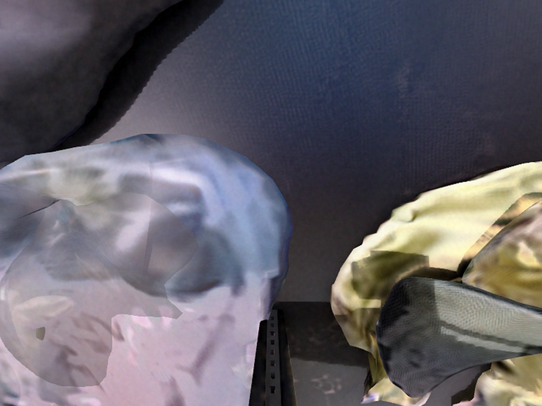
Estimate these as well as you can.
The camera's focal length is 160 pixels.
**Question:** Please state the horizontal and vertical adjustment that aligns the gripper's axis with the surface at 350,218. No need to be exact.
**Answer:** Right: 4 centimetres and up: 7 centimetres

**Question:** Starting from the current fingertip position, how should the arm move in the gripper frame to reach the surface at 348,178? No need to be exact.
**Answer:** Right: 4 centimetres, up: 9 centimetres and forward: 1 centimetre

**Question:** What lateral correction lines the TCP up with the surface at 377,90? No need to be exact.
**Answer:** Right: 5 centimetres

**Question:** Which way, up or down in the wrist camera picture, should the jaws move so they point straight at the surface at 377,90?
**Answer:** Up

